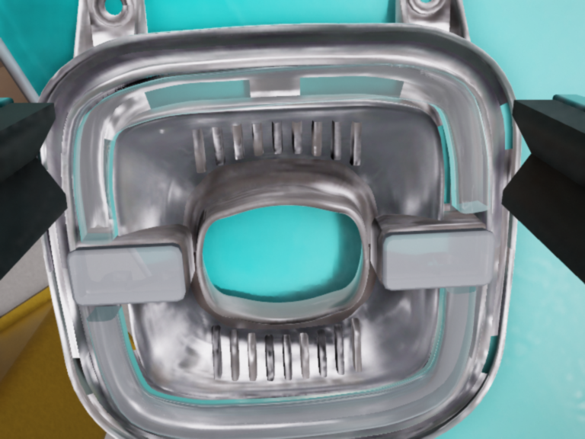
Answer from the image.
**In which direction and by how much should the end effector translate sideways to align with the surface at x=296, y=121, in meters? Use a full sentence.**
Measured sideways from the fingers, the position of the surface at x=296, y=121 is 0.003 meters right.

**The surface at x=151, y=145: how do the jaws need to move on all three axes to get there, in meters? Use a full sentence.**
I can touch the surface at x=151, y=145 with my fingertips by moving 0.034 meters left, 0.008 meters down and 0.029 meters forward.

**For the surface at x=140, y=13, what's the left/right correction for the gripper, in meters? Use a full sentence.**
In the left-right direction, the surface at x=140, y=13 is displaced from the claw by 0.034 meters left.

**Checking: how far is the surface at x=140, y=13 from my camera right now, in meters? Use a full sentence.**
Along the camera's viewing axis, the surface at x=140, y=13 is 0.153 meters out.

